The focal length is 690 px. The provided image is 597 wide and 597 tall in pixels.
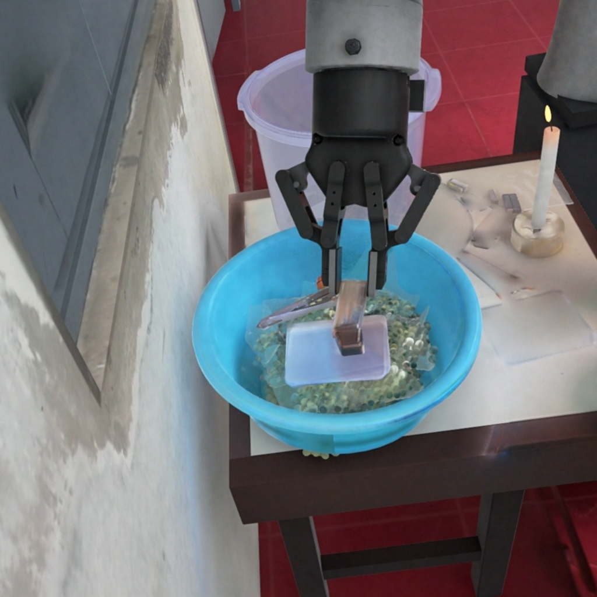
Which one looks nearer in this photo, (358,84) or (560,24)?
(358,84)

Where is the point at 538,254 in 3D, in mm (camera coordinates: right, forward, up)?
(260, 750, 48)

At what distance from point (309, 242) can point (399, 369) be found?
0.554 ft

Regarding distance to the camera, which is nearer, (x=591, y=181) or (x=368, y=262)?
(x=368, y=262)

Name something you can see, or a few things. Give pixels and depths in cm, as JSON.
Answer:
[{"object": "candle holder", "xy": [533, 237], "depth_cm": 74.6}, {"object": "grey orange utensil", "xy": [265, 323], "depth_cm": 64.1}, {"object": "clear plastic bag", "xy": [265, 341], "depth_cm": 62.9}]

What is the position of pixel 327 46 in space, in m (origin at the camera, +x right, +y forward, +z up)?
(0.021, 0.499, 0.182)

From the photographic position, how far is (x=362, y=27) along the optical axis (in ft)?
1.59

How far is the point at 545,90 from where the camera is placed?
958mm

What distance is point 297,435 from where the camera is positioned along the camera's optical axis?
0.57 metres

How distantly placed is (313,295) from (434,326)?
0.12 m

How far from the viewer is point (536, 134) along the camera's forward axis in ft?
3.33

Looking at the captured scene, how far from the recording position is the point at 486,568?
85.9cm

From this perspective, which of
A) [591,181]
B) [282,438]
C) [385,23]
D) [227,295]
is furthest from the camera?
[591,181]

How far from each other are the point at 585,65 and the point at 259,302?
55.6 centimetres

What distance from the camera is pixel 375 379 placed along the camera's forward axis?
22.90 inches

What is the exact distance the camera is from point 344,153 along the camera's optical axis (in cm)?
53.9

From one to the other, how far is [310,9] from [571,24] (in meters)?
0.53

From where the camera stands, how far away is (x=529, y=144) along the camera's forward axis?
1050mm
